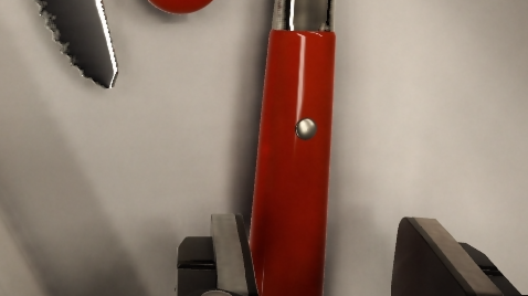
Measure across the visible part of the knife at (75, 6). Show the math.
Actual size ~ 1.3 cm
Edges: (40, 16), (102, 0)
Apparent size = sqrt((102 - 40)**2 + (16 - 0)**2) = 64 px
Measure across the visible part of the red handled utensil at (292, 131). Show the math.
Actual size ~ 1.6 cm
Edges: (259, 130), (331, 134)
Apparent size = sqrt((331 - 259)**2 + (134 - 130)**2) = 72 px
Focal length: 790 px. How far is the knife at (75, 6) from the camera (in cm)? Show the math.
Distance = focal length * actual size / apparent size = 790 * 1.3 / 64 = 16.0 cm
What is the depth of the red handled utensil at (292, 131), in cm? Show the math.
Distance = focal length * actual size / apparent size = 790 * 1.6 / 72 = 17.6 cm
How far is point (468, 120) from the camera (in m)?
0.186
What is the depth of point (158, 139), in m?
0.173
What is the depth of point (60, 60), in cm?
16.6
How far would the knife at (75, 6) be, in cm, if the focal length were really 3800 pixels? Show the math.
Distance = focal length * actual size / apparent size = 3800 * 1.3 / 64 = 77.2 cm
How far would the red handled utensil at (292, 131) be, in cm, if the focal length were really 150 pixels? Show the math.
Distance = focal length * actual size / apparent size = 150 * 1.6 / 72 = 3.3 cm
